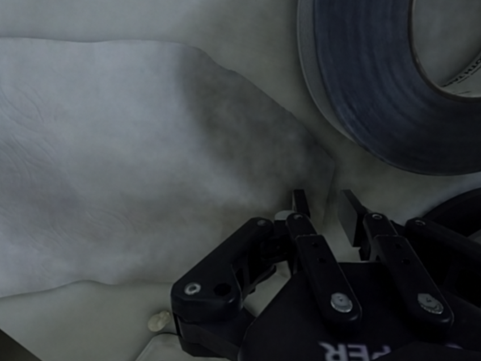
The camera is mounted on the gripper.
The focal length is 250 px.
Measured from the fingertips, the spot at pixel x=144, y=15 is 14.9 cm away.
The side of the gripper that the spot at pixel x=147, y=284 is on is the left.
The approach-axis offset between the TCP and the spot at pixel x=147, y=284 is 1.0 cm.
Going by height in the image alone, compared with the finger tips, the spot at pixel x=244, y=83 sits higher.
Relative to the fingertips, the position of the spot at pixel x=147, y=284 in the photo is lower.
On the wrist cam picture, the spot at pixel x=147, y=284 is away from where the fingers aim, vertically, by 8.6 cm down.
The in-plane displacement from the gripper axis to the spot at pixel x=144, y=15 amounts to 10.2 cm left and 10.8 cm up.
